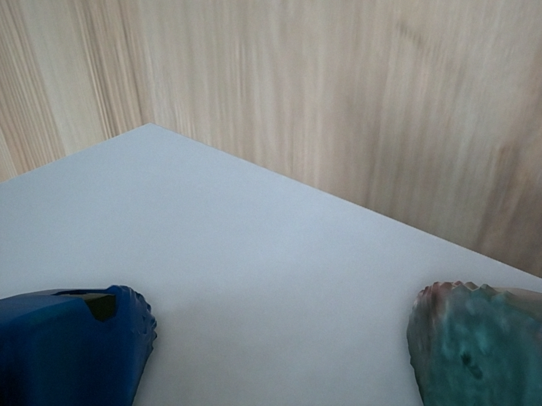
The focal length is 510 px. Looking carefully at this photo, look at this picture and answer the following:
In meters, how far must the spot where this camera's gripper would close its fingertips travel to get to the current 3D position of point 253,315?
0.004

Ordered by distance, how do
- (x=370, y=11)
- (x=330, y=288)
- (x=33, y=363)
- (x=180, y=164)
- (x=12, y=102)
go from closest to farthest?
(x=33, y=363) → (x=330, y=288) → (x=180, y=164) → (x=370, y=11) → (x=12, y=102)

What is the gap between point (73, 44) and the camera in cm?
25.3

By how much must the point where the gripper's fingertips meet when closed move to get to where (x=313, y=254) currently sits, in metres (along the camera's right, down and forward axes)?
(0.006, -0.010, 0.012)

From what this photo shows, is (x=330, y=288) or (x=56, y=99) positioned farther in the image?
(x=56, y=99)

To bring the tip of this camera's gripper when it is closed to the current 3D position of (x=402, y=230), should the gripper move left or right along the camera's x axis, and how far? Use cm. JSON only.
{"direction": "right", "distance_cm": 2.4}

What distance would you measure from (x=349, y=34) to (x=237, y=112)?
6.3 centimetres

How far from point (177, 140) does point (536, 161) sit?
99 millimetres

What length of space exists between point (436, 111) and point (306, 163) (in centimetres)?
5.8

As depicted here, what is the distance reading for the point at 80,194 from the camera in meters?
0.11

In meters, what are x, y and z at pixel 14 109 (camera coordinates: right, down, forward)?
(-0.170, -0.062, 0.334)

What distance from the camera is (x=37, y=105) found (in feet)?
1.02

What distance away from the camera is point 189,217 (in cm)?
10.0

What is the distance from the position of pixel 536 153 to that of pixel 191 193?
0.317 ft

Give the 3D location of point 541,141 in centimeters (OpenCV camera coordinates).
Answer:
(7.3, -1.7, 13.7)

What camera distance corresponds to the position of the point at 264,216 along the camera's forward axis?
100 mm

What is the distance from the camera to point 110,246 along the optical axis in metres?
0.09

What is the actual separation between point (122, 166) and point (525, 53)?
10.4 cm

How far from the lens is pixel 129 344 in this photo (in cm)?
6.4

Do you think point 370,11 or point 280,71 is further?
point 280,71

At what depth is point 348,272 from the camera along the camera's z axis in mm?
86

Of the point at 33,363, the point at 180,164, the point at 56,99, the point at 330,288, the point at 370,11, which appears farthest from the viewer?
the point at 56,99

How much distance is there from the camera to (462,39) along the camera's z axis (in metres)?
0.14

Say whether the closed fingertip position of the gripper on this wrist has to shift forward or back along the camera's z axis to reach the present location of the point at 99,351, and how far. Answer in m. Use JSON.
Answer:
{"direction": "back", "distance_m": 0.020}

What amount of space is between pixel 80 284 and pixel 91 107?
208 mm

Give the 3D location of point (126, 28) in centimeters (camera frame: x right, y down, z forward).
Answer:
(-6.3, -7.6, 22.1)

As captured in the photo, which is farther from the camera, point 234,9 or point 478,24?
point 234,9
